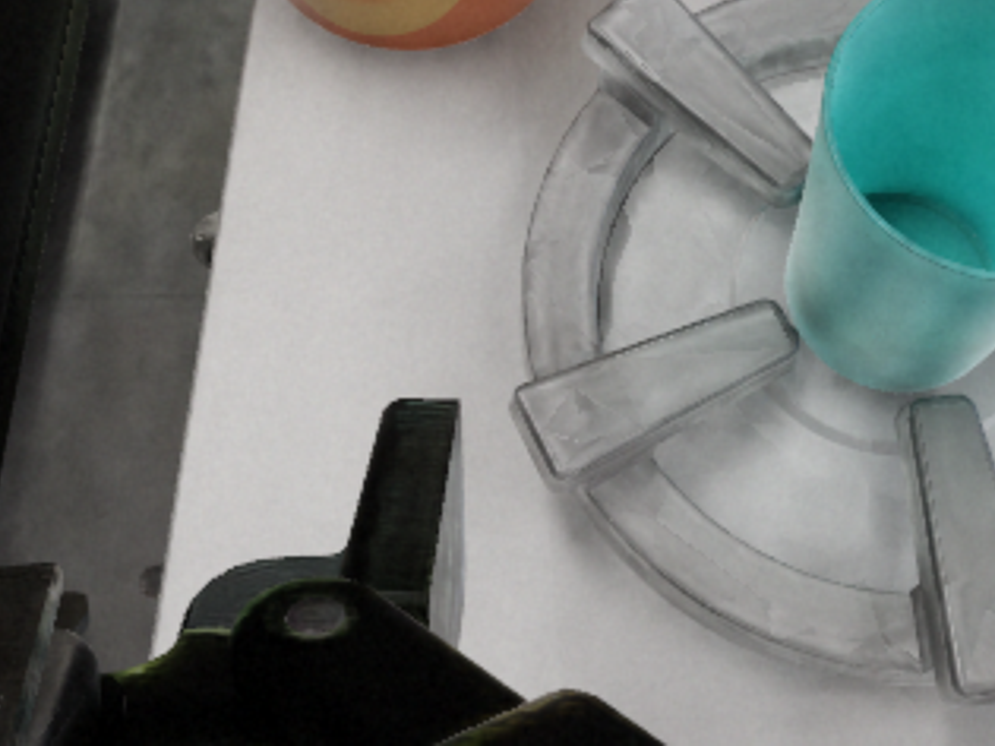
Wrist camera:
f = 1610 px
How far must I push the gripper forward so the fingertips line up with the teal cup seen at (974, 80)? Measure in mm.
Approx. 98 mm
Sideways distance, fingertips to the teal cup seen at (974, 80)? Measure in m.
Right: 0.032 m
